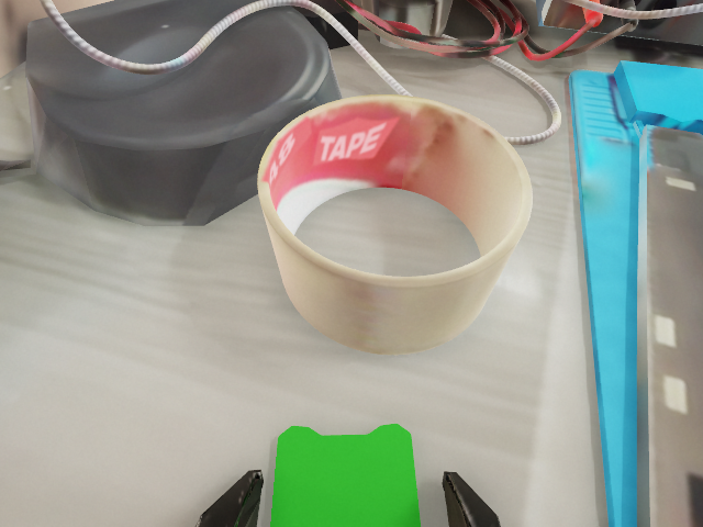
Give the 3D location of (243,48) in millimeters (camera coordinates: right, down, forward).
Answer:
(-53, -105, 192)

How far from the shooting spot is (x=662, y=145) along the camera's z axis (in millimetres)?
185

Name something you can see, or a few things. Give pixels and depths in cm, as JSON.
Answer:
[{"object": "beige tape roll", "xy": [441, 144], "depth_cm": 15.4}, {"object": "blue silicone repair mat", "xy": [614, 200], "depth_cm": 17.3}, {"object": "white spiral cable", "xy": [190, 54], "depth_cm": 17.5}]

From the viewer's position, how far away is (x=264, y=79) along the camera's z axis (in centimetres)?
17.7

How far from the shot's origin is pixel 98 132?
15.5cm

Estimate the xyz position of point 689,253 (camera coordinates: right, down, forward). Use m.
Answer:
(0.127, -0.004, 0.149)

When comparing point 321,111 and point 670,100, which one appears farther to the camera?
point 670,100

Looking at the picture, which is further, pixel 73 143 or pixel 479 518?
pixel 73 143

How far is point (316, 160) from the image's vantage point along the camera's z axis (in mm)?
156

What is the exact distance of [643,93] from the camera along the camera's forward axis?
0.206 meters

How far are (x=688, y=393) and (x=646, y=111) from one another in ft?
0.482

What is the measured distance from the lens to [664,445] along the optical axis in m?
0.111

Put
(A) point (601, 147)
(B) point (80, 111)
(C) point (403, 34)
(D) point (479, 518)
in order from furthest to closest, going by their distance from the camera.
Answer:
(C) point (403, 34)
(A) point (601, 147)
(B) point (80, 111)
(D) point (479, 518)

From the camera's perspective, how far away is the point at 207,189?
0.160 m

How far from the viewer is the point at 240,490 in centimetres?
10.0

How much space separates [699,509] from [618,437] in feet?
0.072

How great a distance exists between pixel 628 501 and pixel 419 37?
233 mm

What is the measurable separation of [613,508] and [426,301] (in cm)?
7.6
